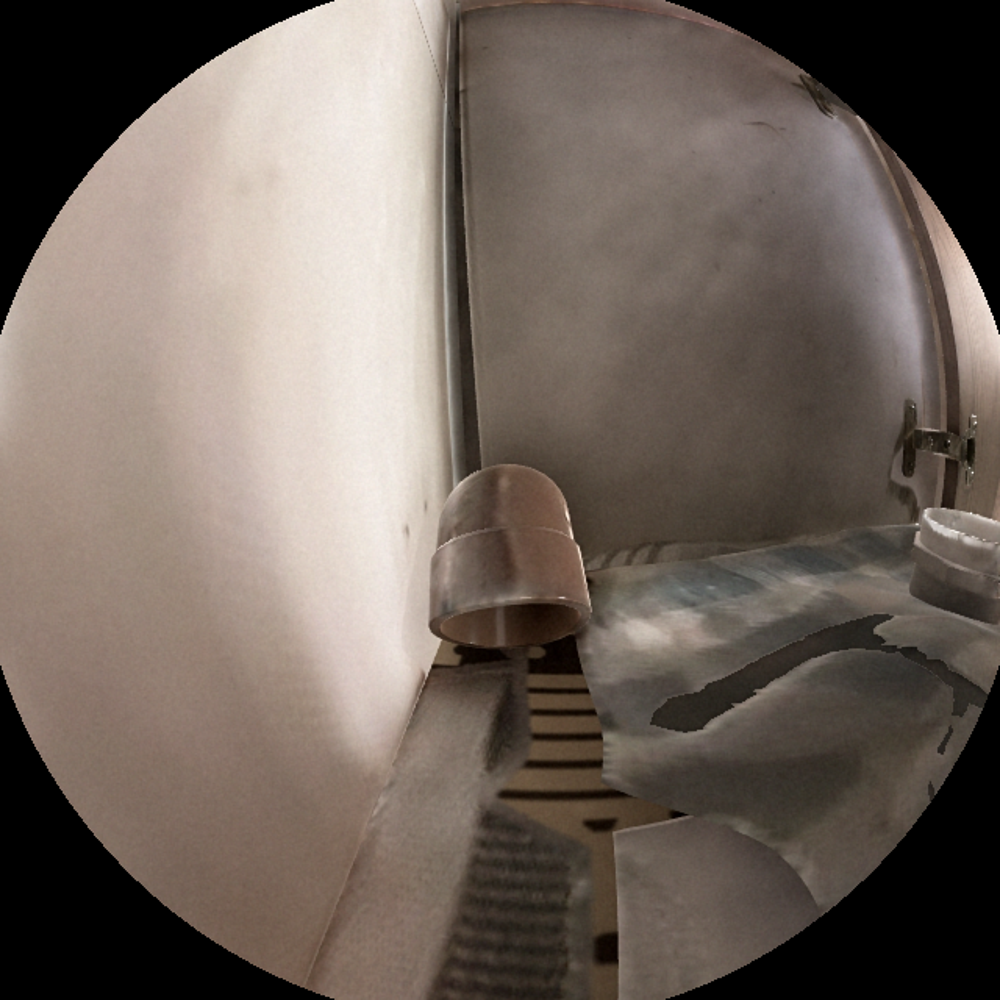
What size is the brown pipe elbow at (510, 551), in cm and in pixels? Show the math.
True span ≈ 4.7 cm
Endpoints: (510, 464), (510, 648)
Span in pixels = 648 − 464 = 184 px
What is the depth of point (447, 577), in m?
0.069
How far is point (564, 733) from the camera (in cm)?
6.8
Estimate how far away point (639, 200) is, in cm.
10.5
